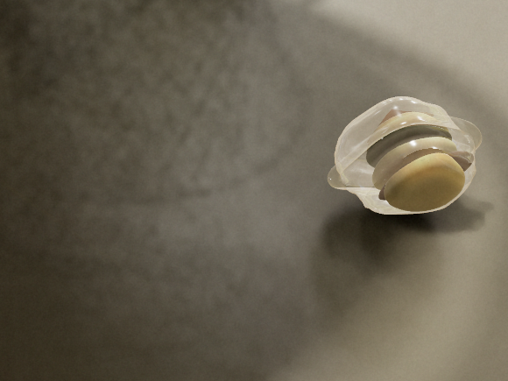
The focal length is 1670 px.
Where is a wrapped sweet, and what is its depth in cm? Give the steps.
Pixel: (398, 177)
Endpoints: (345, 127), (465, 189)
Apparent size = √((465 - 345)² + (189 - 127)²) = 135 px
Physical size ≈ 4.2 cm
Depth = focal length · physical size / apparent size = 1670 · 4.2 / 135 = 52.0 cm
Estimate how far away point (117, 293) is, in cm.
45.6
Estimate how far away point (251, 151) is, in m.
0.540
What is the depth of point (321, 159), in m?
0.543
